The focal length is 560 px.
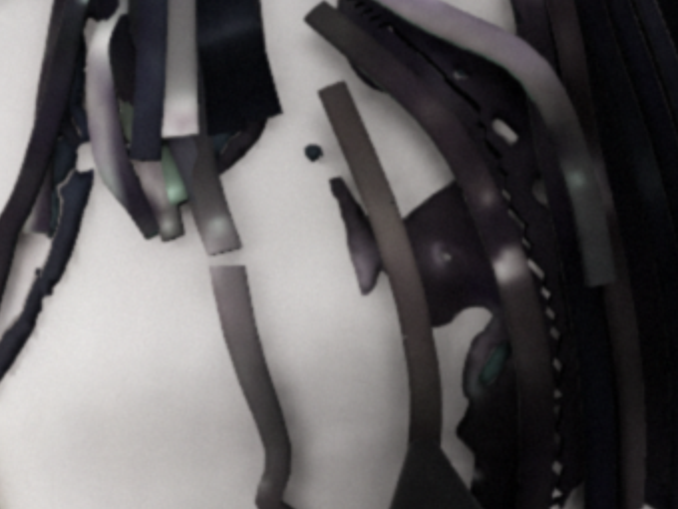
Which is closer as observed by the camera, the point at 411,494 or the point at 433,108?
the point at 411,494

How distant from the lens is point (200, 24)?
0.12 m

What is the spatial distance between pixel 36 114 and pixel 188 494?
0.09 metres

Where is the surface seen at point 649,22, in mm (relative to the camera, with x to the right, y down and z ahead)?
(74, -54, 112)

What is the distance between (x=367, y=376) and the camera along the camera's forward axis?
112 mm

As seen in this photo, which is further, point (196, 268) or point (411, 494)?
point (196, 268)

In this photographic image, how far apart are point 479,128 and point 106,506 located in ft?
0.38

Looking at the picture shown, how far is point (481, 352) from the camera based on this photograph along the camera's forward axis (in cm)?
10.9

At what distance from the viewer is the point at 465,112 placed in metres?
0.11

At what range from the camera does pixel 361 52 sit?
0.11 m

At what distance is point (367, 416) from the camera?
0.11 meters

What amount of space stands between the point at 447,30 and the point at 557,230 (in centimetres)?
4.8

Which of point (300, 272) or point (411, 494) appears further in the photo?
point (300, 272)

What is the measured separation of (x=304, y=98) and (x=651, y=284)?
86 mm

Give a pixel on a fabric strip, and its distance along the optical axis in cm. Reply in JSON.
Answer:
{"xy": [405, 300], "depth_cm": 10.6}

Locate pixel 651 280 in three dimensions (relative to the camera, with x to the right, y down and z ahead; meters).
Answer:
(0.067, 0.007, 0.109)

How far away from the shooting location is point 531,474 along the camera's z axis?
102 mm

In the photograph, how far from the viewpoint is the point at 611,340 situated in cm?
10.8
